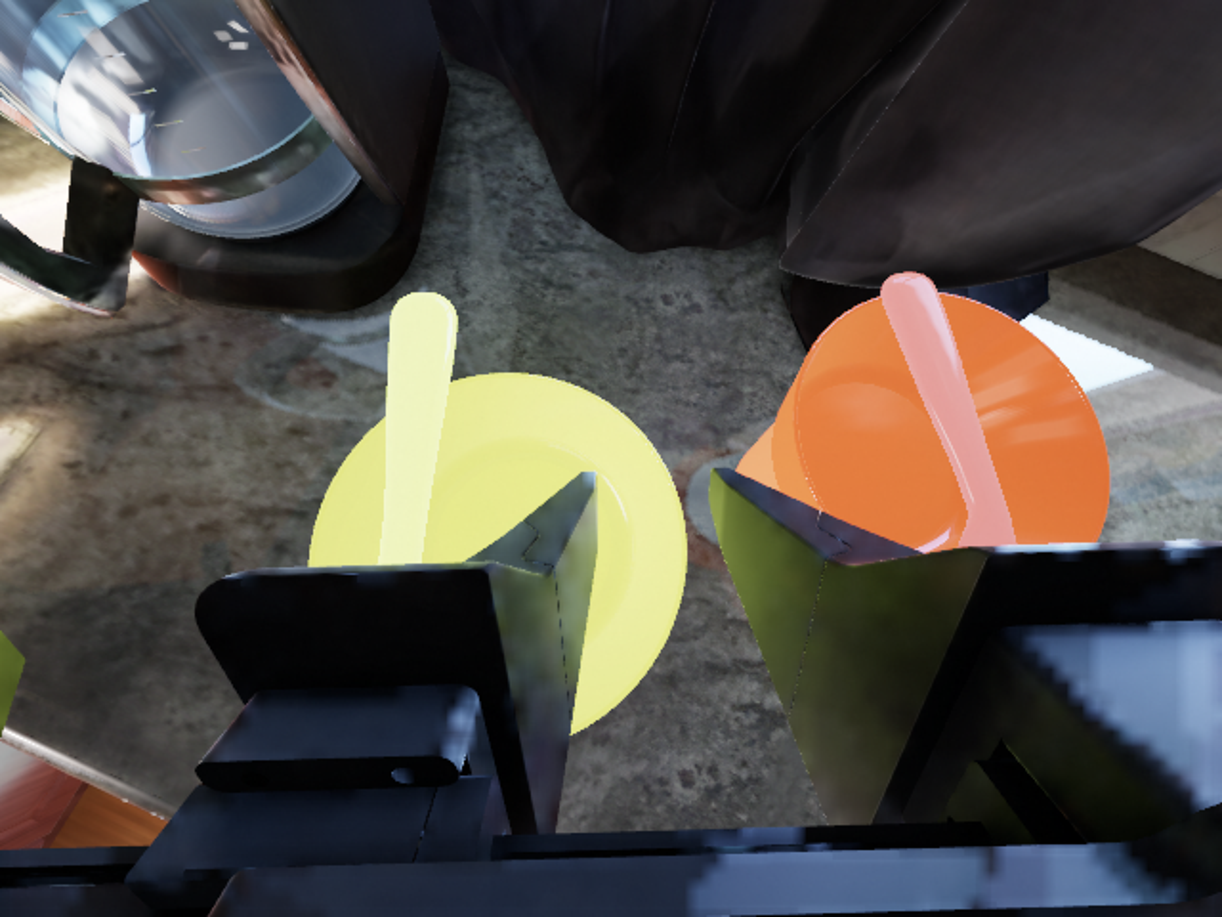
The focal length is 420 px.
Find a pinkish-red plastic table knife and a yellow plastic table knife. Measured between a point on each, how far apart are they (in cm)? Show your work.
Pinkish-red plastic table knife: pixel (955, 423), depth ≈ 14.6 cm
Yellow plastic table knife: pixel (411, 346), depth ≈ 13.9 cm
Offset in the image plane ≈ 18.9 cm
Depth offset = 14.6 − 13.9 = 0.7 cm
Total distance = √(offset in the image plane² + depth offset²) = √(18.9² + 0.7²) = 18.9 cm
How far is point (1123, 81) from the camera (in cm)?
17.0
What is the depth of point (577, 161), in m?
0.308
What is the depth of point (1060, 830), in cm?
3.6
